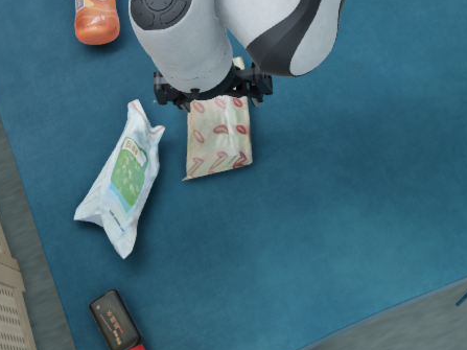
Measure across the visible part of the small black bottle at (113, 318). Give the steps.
Real size: about 8.0 cm
Endpoints: (101, 295), (130, 349)
Size in the image = sqrt((130 - 101)^2 + (349 - 295)^2) = 61 px
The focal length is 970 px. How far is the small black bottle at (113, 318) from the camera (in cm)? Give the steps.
Distance from the camera = focal length * real size / size in the image = 970 * 8.0 / 61 = 127.2 cm
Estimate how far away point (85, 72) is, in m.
1.447
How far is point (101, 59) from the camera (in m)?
1.448
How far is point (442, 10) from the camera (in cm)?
133.8
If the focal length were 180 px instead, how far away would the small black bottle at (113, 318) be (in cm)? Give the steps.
Distance from the camera = focal length * real size / size in the image = 180 * 8.0 / 61 = 23.6 cm
